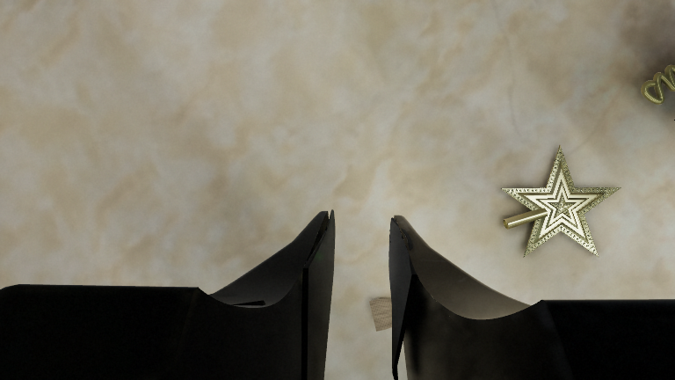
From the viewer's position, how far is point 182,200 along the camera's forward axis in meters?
0.34

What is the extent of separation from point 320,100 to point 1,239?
1.081ft

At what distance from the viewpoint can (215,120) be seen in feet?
1.09

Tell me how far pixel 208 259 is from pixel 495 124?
0.900 ft

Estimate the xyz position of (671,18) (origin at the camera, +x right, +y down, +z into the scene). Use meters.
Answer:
(0.266, -0.136, 0.297)

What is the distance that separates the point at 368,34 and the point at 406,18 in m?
0.03

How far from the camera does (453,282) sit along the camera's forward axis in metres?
0.08

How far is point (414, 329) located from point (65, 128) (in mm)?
383

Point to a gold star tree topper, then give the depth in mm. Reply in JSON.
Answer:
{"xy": [548, 208], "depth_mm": 302}

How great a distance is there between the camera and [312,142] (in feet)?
1.06

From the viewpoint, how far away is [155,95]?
337 mm

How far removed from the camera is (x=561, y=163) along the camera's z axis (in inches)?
11.91

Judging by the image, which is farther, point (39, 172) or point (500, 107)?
point (39, 172)

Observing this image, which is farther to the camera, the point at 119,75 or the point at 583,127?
the point at 119,75

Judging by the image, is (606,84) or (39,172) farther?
(39,172)

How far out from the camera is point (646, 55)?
0.30 meters

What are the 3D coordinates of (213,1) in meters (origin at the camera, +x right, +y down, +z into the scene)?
(-0.110, -0.167, 0.331)

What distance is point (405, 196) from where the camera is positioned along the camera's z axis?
1.044ft
